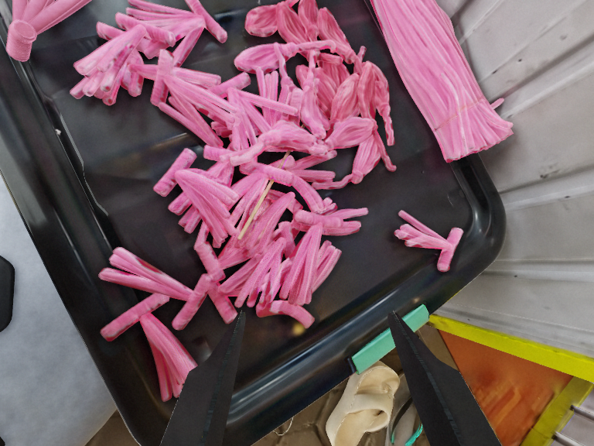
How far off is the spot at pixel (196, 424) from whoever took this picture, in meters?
0.071
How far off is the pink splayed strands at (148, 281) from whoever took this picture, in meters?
0.196
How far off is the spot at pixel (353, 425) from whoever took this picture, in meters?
0.580
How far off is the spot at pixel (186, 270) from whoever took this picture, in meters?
0.216
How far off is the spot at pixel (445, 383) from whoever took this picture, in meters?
0.081
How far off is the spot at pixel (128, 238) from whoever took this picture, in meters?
0.208
